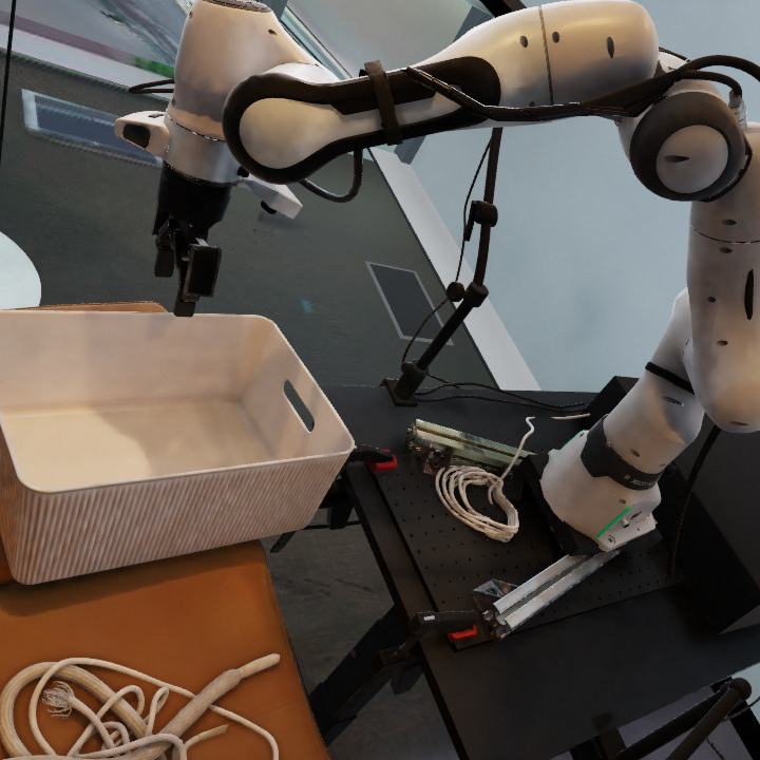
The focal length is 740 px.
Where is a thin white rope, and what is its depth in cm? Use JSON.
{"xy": [39, 738], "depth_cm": 72.8}
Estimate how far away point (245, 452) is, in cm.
108.6
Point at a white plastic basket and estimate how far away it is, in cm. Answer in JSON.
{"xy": [103, 464], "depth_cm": 95.8}
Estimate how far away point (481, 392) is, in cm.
135.9
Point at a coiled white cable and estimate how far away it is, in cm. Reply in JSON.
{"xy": [511, 510], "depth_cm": 114.3}
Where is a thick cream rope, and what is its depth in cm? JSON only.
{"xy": [235, 675], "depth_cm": 85.6}
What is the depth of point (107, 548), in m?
0.81
